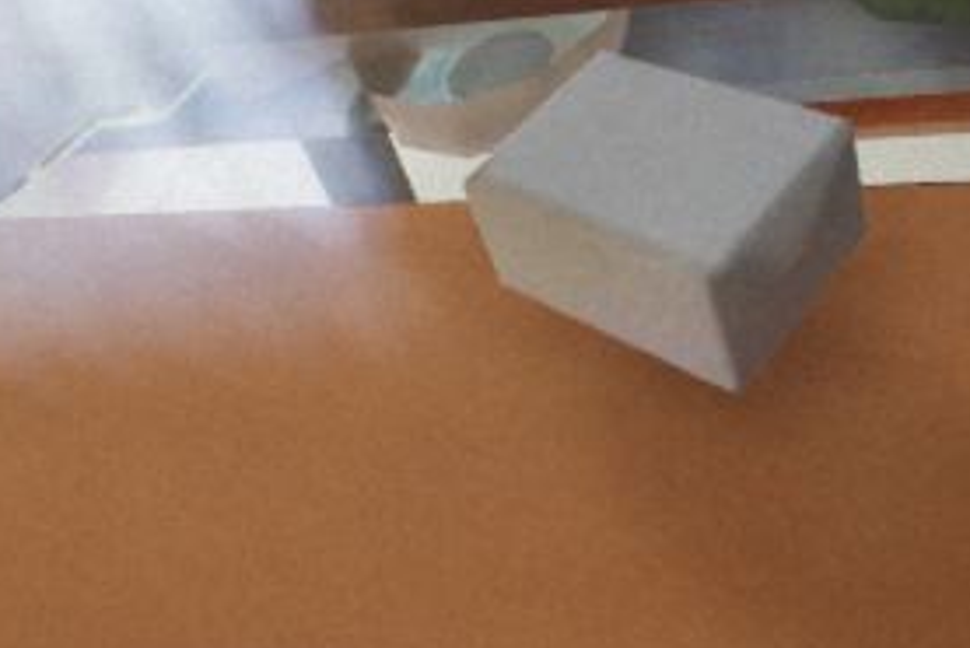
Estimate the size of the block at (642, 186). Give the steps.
True span ≈ 3.6 cm
Opposite edges: (518, 128), (832, 276)
Span in pixels = √((832 - 518)² + (276 - 128)²) = 347 px
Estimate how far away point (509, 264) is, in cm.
13.3
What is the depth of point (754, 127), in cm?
12.2
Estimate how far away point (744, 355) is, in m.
0.116
